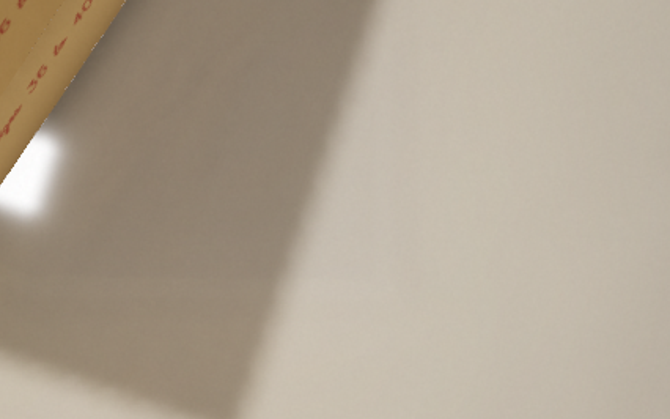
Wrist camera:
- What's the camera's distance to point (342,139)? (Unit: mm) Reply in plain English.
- Point (342,139) lies at roughly 304 mm from the camera.
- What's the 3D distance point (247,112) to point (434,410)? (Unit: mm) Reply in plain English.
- As the crow flies, point (247,112) to point (434,410) is 96 mm.
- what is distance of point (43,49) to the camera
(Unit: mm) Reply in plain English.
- Looking through the camera, point (43,49) is about 283 mm away.
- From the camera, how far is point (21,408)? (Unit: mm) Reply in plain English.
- From the lens, point (21,408) is about 294 mm away.
